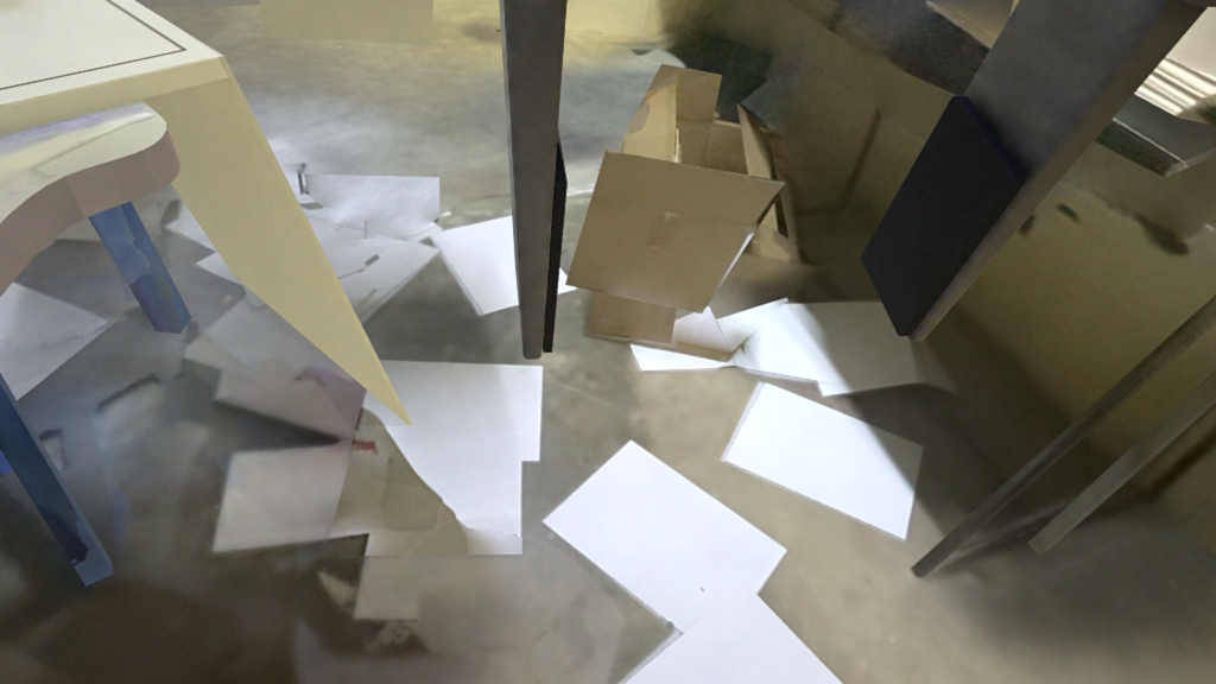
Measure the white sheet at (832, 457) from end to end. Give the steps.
True size ~ 35.1 cm
Edge pixels: (745, 419), (915, 493)
Size in the image = sqrt((915 - 745)**2 + (493 - 419)**2) = 185 px
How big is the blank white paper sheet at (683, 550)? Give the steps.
True size ~ 32.6 cm
Edge pixels: (590, 477), (735, 591)
Size in the image = sqrt((735 - 590)**2 + (591 - 477)**2) = 184 px
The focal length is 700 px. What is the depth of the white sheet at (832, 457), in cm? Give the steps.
Depth = focal length * true size / size in the image = 700 * 35.1 / 185 = 132.8 cm
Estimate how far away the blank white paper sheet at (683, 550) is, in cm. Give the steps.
Depth = focal length * true size / size in the image = 700 * 32.6 / 184 = 124.0 cm
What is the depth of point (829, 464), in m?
1.394
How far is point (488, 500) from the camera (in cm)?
126.3
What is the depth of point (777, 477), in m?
1.359
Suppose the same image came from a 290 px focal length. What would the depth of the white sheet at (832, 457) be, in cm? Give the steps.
Depth = focal length * true size / size in the image = 290 * 35.1 / 185 = 55.0 cm
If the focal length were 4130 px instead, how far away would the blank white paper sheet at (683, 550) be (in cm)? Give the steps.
Depth = focal length * true size / size in the image = 4130 * 32.6 / 184 = 731.7 cm
